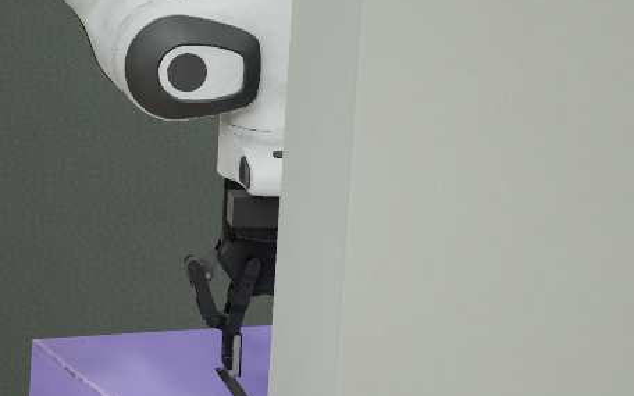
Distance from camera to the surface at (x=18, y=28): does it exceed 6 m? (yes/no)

No

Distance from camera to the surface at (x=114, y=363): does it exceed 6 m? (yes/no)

No

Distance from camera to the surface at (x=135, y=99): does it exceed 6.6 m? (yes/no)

No

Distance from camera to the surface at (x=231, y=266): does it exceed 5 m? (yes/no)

No

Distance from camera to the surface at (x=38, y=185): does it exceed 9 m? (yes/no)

No

